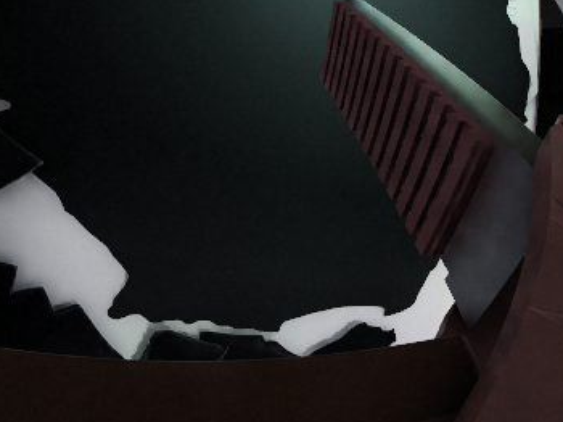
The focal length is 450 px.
checking depth order, pixel (414, 81) or pixel (386, 197) nearer the camera?
pixel (414, 81)
Give me the range from the camera to pixel (319, 102). Answer in millimeters. Digits only.
226
Distance of pixel (428, 58) from the lens in millimeters? Digits only.
67
Could you tell me how far apart pixel (161, 232) and pixel (320, 192) really are in millimeters? Digits only.
87
Looking at this photo, what's the depth of pixel (320, 192) in millimeters? Digits only.
242
